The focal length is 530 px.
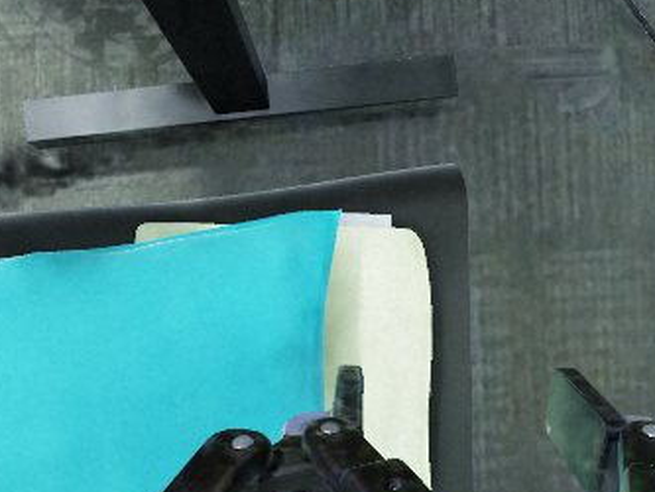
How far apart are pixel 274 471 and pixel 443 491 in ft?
0.953

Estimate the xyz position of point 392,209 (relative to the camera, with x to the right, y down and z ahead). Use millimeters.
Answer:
(48, -23, 387)

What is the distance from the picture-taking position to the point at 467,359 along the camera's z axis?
36.3 centimetres

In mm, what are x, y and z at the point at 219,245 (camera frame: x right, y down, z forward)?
(-60, 2, 311)

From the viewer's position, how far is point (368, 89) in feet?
2.562

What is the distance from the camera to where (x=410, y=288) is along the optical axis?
1.161 ft

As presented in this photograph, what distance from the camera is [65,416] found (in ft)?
0.891

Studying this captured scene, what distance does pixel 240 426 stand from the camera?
0.275 meters

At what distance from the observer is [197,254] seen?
306mm

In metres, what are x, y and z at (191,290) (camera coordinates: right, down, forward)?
(-0.072, 0.026, 0.295)

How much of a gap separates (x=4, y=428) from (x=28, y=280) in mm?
78

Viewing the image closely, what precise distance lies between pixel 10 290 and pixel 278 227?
146mm

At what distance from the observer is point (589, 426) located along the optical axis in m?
0.125

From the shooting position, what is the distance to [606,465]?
11.7cm

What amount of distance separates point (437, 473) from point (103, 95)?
0.692 meters

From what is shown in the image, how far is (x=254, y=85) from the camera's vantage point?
0.715m
